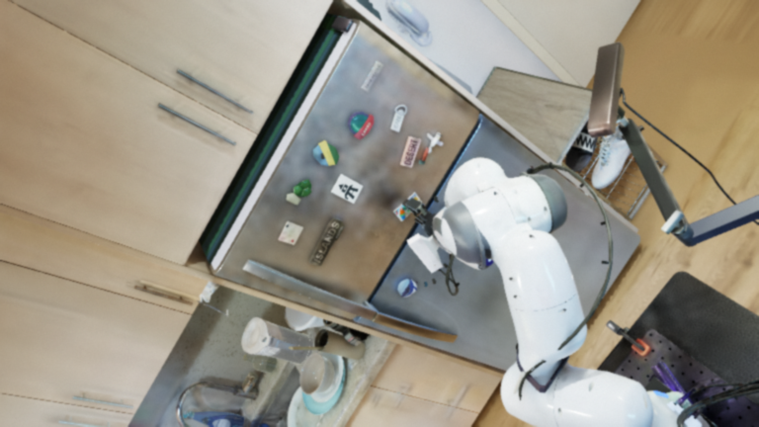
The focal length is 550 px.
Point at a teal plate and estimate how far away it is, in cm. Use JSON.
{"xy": [314, 408], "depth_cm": 218.4}
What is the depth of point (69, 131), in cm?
121.4
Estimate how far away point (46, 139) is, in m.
1.20
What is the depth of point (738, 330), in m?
1.12
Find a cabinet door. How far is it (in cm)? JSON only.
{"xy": [139, 160], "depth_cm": 130.6}
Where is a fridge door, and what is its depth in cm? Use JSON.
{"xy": [353, 255], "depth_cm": 160.6}
